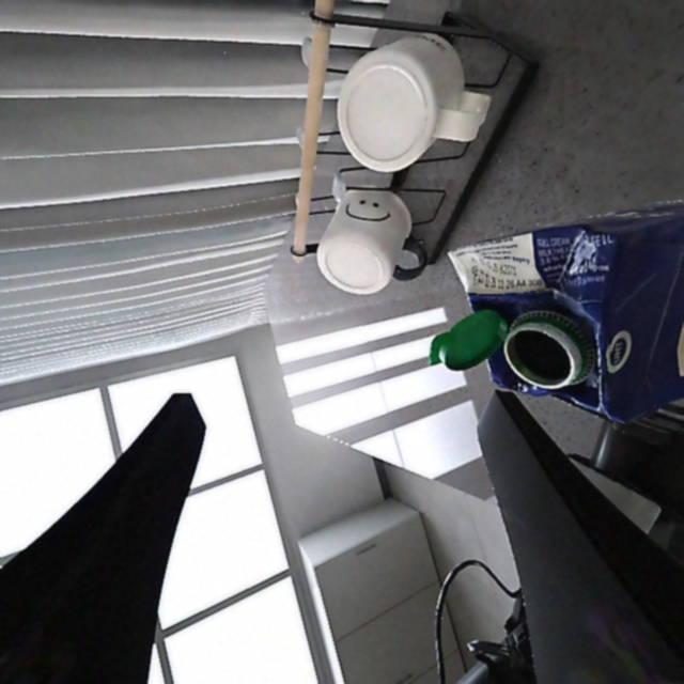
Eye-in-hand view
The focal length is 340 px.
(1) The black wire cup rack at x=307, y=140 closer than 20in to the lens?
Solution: Yep
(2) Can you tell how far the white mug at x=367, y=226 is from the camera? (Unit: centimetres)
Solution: It's about 34.3cm away.
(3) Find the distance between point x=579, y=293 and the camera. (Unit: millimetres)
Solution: About 105mm.
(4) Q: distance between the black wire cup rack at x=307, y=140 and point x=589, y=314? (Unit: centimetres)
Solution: The distance is about 29.8cm.
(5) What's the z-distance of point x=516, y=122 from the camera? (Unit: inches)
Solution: Maybe 12.3in.
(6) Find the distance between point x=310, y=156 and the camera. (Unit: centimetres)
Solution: About 32.7cm.
